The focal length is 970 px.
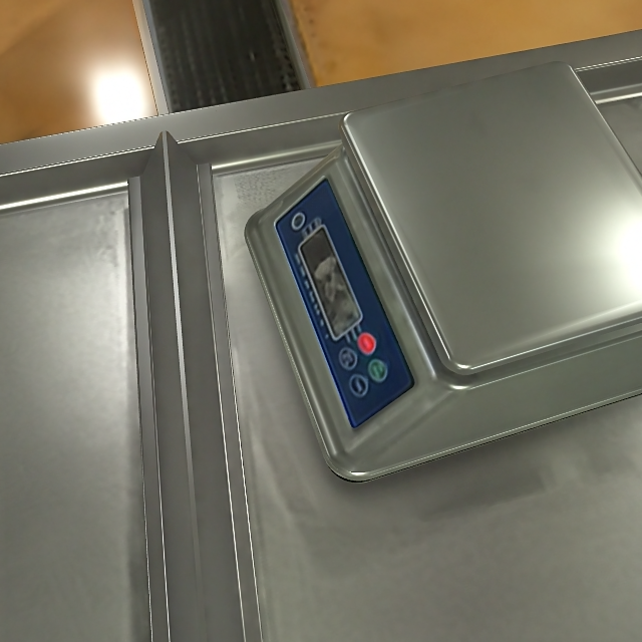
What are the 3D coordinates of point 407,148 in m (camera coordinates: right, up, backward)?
(0.061, 0.121, -0.685)

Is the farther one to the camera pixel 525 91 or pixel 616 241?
pixel 525 91

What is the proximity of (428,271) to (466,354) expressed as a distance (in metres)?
0.07

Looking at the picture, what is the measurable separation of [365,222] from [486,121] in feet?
0.37

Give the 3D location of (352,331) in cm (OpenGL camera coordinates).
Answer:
(2.2, -0.7, -68.4)

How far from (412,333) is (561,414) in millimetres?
133

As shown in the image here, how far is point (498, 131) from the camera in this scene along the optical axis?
2.272 ft

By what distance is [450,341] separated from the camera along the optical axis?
60.8 centimetres

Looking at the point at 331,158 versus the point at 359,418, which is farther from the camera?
the point at 331,158

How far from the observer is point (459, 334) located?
61.0 centimetres

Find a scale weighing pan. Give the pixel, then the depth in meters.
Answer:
(516, 226), 0.649 meters

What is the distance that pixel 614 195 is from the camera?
666mm

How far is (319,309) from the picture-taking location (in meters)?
0.71

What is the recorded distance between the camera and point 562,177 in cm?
67.1

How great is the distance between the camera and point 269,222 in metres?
0.76

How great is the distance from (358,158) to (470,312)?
14.4cm

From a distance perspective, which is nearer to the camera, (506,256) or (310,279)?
(506,256)

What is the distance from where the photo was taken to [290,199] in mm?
750
